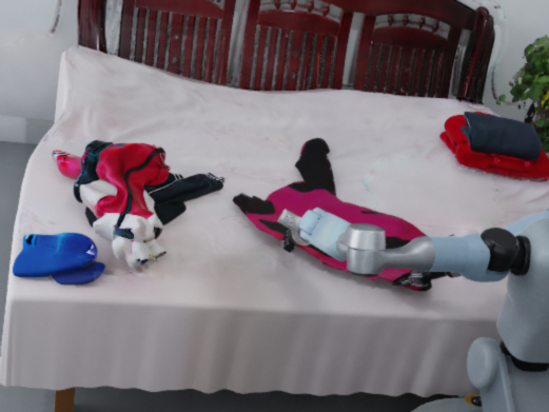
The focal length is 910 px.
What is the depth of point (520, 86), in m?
3.802
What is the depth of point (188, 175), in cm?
306.7
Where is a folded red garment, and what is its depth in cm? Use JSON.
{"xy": [547, 171], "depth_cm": 349.4}
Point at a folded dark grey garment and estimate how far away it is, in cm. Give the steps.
Pixel: (489, 128)
Edges: (460, 130), (542, 143)
Apparent size = sqrt((542 - 460)^2 + (143 - 130)^2) = 83 px
Real size ≈ 32.2 cm
Depth = focal length * real size / apparent size = 910 * 32.2 / 83 = 353.0 cm
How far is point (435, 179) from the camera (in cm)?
338.9
